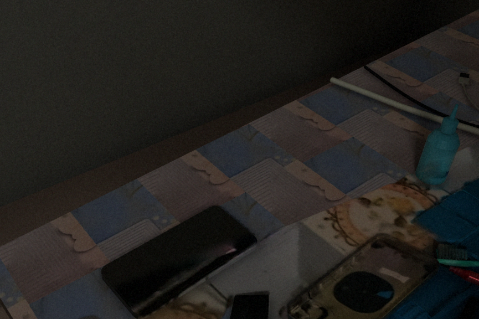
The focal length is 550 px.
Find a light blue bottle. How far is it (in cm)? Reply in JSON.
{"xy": [438, 162], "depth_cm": 60.3}
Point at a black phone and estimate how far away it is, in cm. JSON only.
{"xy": [184, 269], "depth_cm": 53.2}
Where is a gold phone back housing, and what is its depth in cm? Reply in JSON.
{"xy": [333, 317], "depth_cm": 48.8}
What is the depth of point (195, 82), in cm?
196.3
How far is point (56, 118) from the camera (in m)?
1.699
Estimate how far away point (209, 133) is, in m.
2.064
